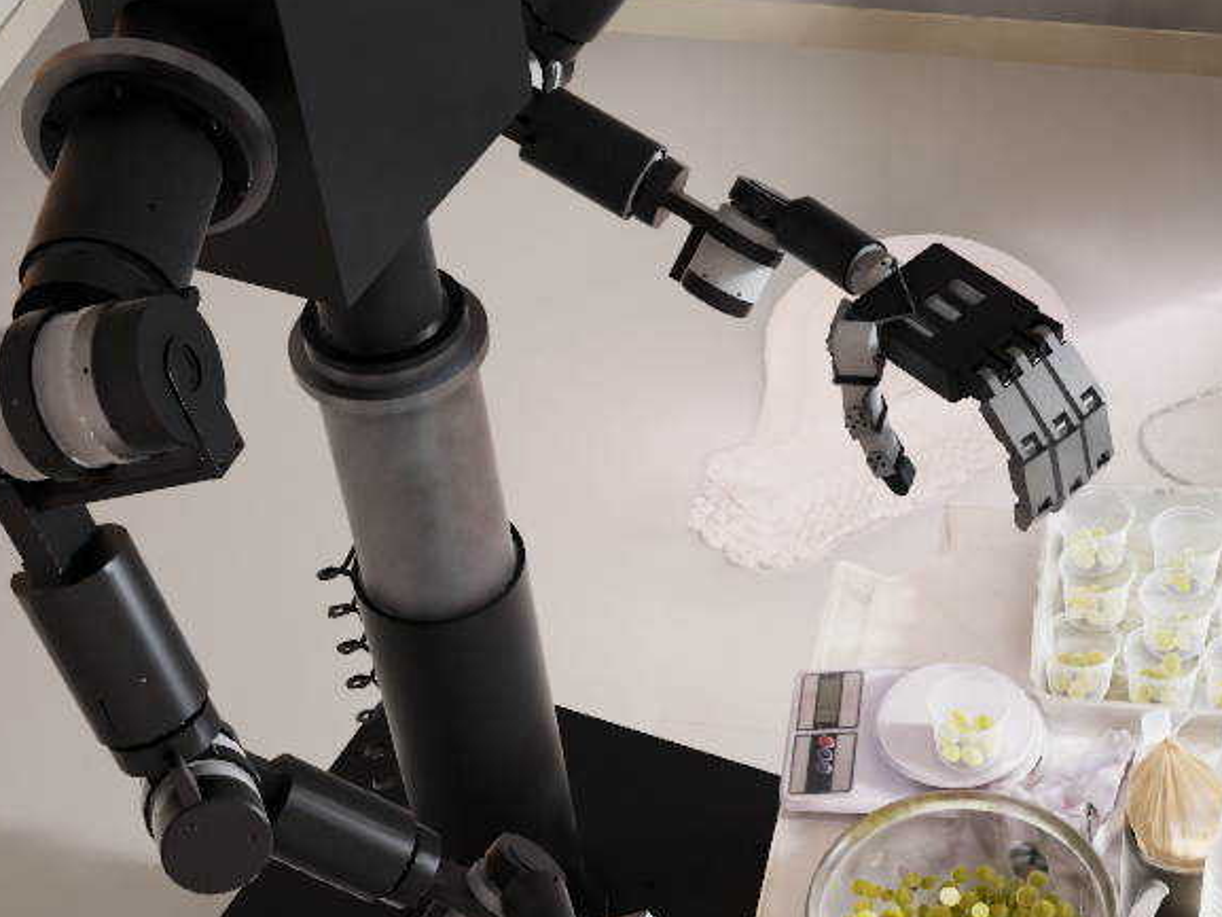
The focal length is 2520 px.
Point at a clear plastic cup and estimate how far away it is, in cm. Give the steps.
Position in the image: (990, 695)
Edges: (967, 671), (967, 772)
Size in pixels = 772 - 671 = 101 px
Physical size ≈ 9.1 cm
Depth = focal length * physical size / size in pixels = 2520 * 9.1 / 101 = 227.0 cm
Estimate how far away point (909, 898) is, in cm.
217.5
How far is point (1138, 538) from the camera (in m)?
2.516
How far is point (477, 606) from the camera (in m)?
2.218
